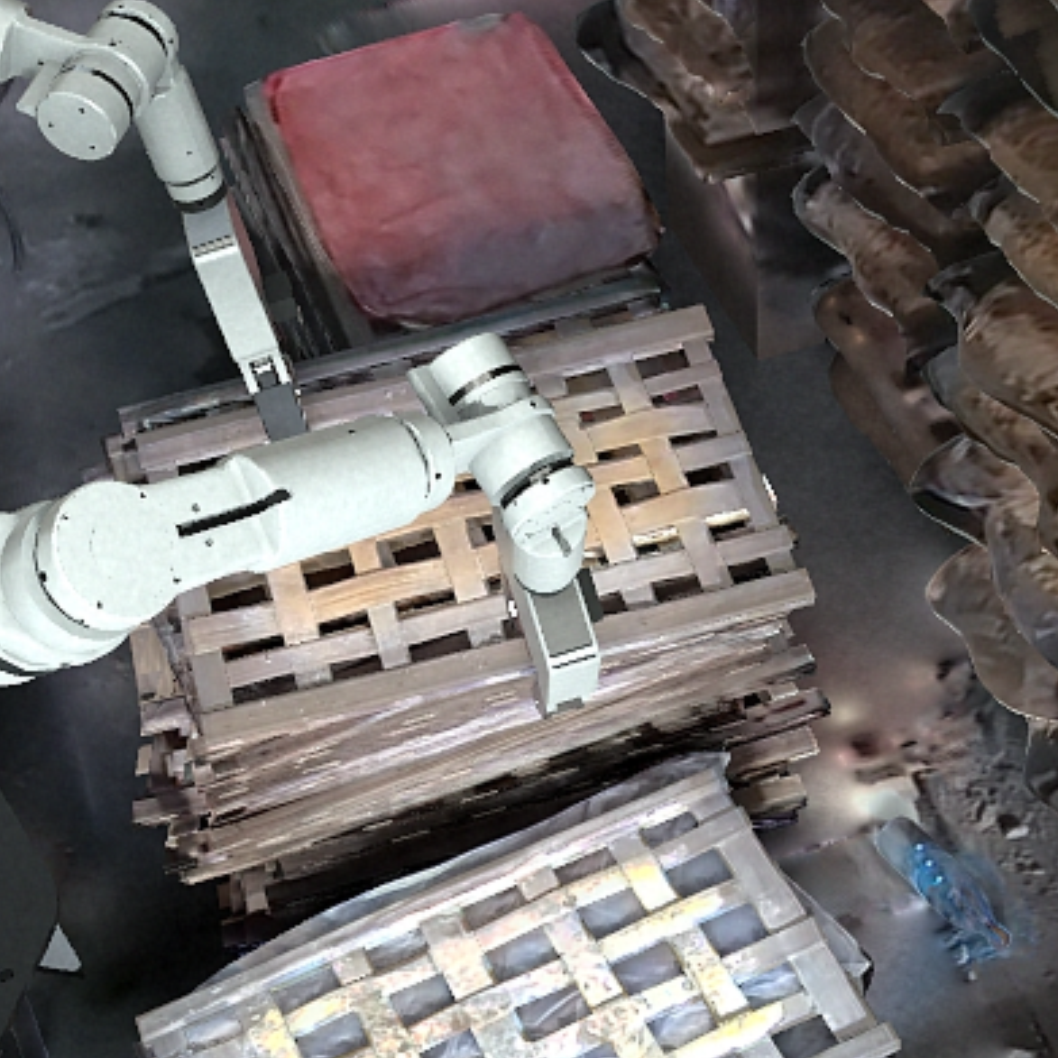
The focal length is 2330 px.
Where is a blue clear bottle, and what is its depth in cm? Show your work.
Pixel: (970, 899)
Edges: (886, 825), (1007, 946)
Span in pixels = √((1007 - 886)² + (946 - 825)²) = 171 px
Physical span ≈ 16.7 cm
Depth = focal length × physical span / span in pixels = 2330 × 16.7 / 171 = 227.5 cm
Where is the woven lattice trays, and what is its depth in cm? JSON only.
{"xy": [626, 575], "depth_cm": 203.0}
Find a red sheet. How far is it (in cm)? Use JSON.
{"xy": [483, 204], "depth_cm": 259.4}
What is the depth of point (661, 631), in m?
1.988
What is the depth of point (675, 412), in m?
2.146
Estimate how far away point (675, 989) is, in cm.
195.4
